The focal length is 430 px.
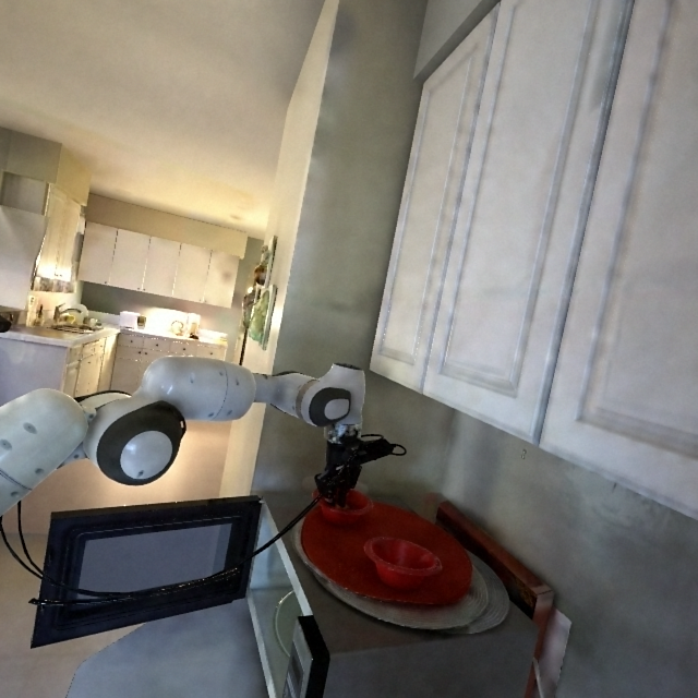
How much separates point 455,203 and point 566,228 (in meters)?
0.349

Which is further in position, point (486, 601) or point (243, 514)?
point (243, 514)

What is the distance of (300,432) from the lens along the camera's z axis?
1.203m

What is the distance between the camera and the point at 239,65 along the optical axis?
6.212 feet

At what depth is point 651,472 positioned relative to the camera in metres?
0.421

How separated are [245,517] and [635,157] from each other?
1.082m

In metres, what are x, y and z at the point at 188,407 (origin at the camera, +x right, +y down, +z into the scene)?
(-0.252, 0.091, 0.668)

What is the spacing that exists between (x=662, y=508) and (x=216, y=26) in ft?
6.775

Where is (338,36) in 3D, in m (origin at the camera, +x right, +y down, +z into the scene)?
(-0.027, -0.823, 1.122)

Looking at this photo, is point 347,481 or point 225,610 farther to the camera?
point 225,610

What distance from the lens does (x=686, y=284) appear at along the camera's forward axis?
16.49 inches

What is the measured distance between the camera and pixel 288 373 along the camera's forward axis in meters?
0.974

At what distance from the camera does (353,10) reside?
44.34 inches

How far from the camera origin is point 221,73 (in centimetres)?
198.4

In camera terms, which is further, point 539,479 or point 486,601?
point 539,479

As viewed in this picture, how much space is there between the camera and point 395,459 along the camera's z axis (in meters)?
1.298

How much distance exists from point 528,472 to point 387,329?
1.590ft
